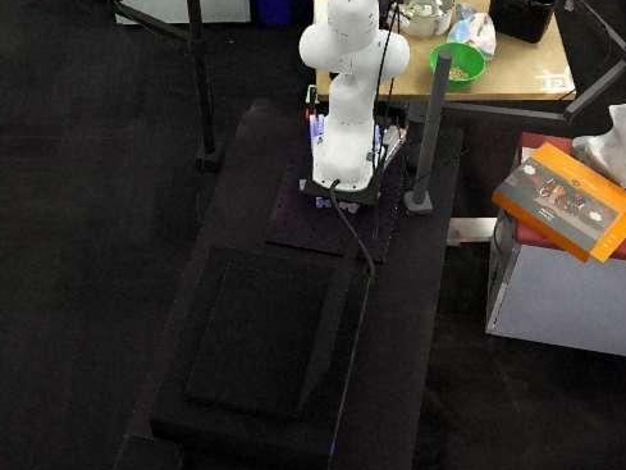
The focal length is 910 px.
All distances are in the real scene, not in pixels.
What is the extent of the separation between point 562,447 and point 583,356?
1.083 feet

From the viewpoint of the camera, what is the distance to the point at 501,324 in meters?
2.866

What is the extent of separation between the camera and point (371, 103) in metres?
2.213

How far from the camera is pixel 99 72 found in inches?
143.49

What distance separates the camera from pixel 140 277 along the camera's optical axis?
305.6 centimetres

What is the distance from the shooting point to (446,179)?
2.391 meters

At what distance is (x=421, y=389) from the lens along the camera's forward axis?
2.021 metres

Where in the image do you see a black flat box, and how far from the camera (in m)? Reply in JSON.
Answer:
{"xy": [292, 323], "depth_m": 1.986}

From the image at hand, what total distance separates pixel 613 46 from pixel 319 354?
101.9cm

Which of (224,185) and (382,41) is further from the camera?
(224,185)

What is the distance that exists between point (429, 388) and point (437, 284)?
0.730m

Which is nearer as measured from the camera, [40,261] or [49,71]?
[40,261]

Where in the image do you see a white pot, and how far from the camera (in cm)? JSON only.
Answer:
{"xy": [434, 24], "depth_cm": 264.7}

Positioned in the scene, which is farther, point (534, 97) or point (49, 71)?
point (49, 71)

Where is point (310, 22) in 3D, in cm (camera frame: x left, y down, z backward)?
(1.1, -89.9, -384.2)

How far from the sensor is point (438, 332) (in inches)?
115.98

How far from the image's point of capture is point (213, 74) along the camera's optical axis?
3643mm

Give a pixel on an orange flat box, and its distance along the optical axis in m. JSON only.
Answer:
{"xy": [597, 214], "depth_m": 2.484}

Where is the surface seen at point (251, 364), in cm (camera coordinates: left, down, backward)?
(13.0, 27.3, -192.3)

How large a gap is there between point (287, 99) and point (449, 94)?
113.2cm

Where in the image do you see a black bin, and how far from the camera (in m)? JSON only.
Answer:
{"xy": [519, 16], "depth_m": 2.607}
